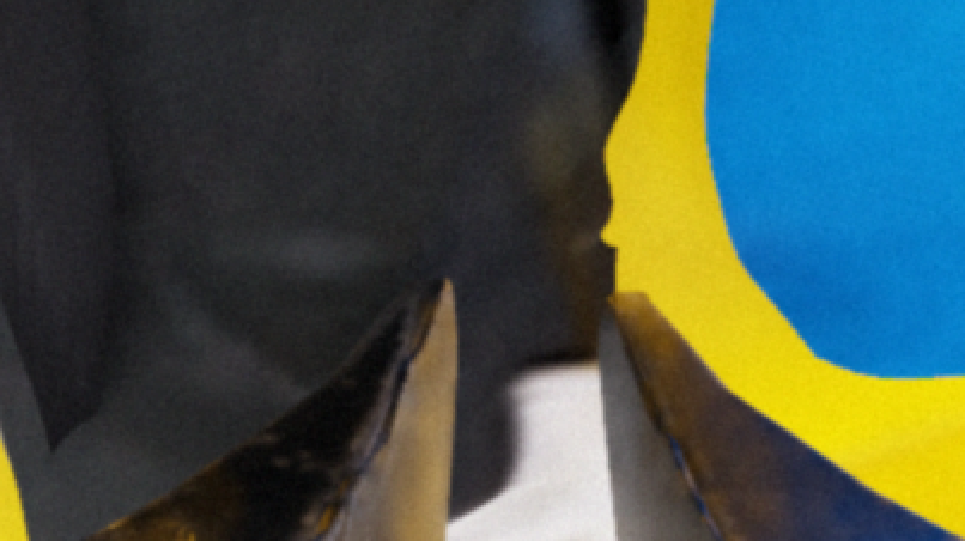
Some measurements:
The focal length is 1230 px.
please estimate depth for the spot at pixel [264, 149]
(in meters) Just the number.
0.155
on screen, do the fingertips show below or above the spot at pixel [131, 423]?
above
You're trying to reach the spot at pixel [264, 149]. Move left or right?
left
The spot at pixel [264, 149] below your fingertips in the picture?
no
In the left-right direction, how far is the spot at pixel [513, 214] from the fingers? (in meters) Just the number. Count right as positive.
-0.002
